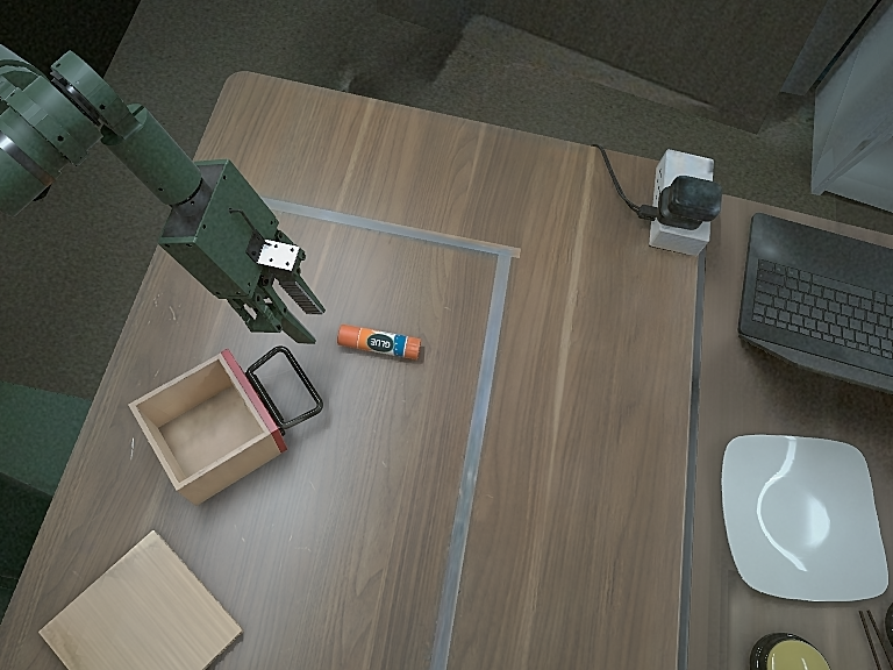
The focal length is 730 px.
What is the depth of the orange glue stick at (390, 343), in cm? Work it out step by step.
True size ≈ 7.9 cm
Edge pixels: (358, 337), (419, 349)
Size in the image = sqrt((419 - 358)^2 + (349 - 337)^2) = 62 px
Distance = focal length * true size / size in the image = 730 * 7.9 / 62 = 93.0 cm
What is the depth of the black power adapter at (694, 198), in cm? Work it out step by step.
True size ≈ 6.7 cm
Edge pixels: (669, 193), (720, 204)
Size in the image = sqrt((720 - 669)^2 + (204 - 193)^2) = 52 px
Distance = focal length * true size / size in the image = 730 * 6.7 / 52 = 94.1 cm
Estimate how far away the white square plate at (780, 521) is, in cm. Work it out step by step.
True size ≈ 20.9 cm
Edge pixels: (805, 437), (805, 599)
Size in the image = 599 - 437 = 162 px
Distance = focal length * true size / size in the image = 730 * 20.9 / 162 = 94.2 cm
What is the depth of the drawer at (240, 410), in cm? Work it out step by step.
True size ≈ 18.9 cm
Edge pixels: (158, 457), (305, 374)
Size in the image = sqrt((305 - 158)^2 + (457 - 374)^2) = 169 px
Distance = focal length * true size / size in the image = 730 * 18.9 / 169 = 81.6 cm
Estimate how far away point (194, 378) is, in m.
0.828
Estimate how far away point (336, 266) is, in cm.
98.4
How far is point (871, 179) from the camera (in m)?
2.072
